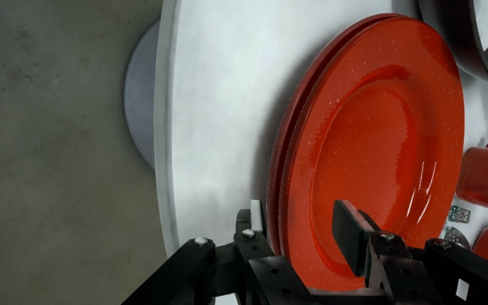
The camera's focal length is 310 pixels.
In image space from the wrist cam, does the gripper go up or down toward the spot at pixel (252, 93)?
Up
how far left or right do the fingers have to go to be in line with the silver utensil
Right by 0.271 meters
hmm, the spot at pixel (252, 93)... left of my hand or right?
Left
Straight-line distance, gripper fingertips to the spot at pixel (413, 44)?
Around 0.182 meters
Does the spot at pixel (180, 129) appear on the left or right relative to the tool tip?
Left
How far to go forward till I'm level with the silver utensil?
Around 0.245 meters
